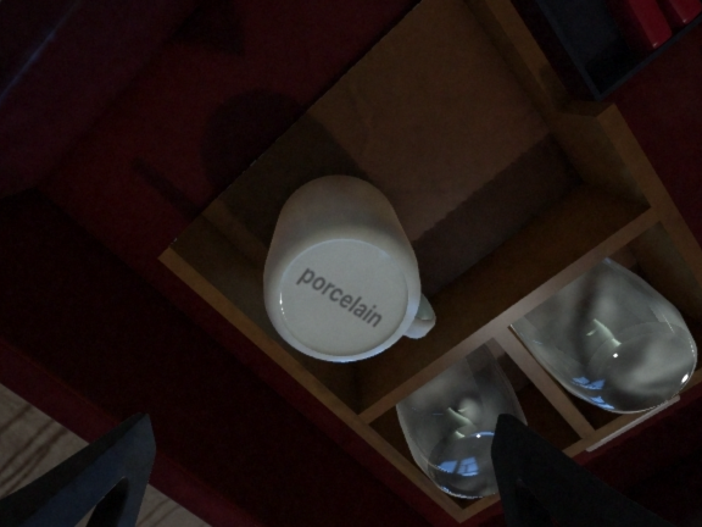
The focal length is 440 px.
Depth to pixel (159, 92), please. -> 0.243 m
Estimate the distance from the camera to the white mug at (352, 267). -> 0.189 m
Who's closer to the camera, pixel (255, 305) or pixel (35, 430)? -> pixel (255, 305)
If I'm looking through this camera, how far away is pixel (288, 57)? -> 0.240 m
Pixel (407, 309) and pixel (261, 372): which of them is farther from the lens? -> pixel (261, 372)
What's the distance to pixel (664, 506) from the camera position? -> 0.358 m
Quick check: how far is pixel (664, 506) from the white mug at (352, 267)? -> 0.358 m
